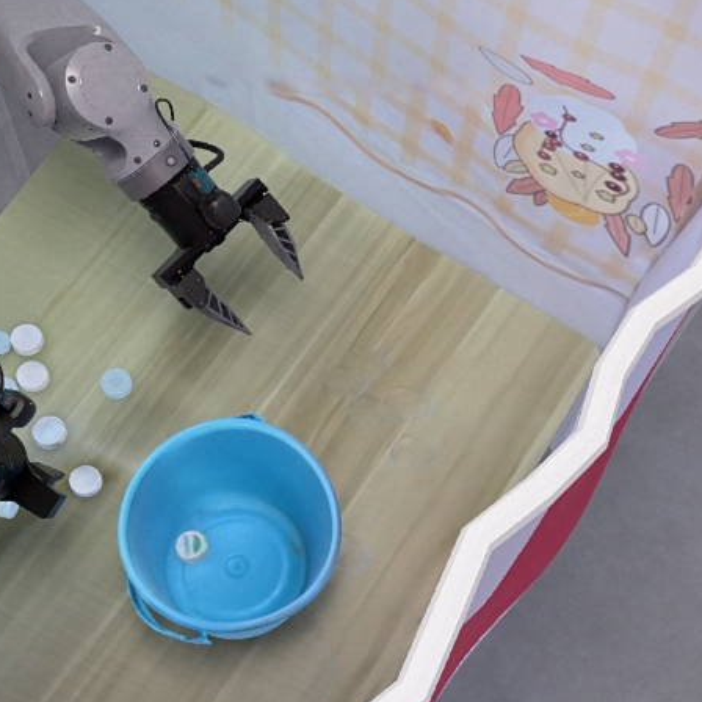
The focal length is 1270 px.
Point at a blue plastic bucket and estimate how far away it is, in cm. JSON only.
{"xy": [182, 488], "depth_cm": 130.3}
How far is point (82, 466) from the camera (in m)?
1.363
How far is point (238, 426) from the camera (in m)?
1.239
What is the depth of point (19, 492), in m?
1.112
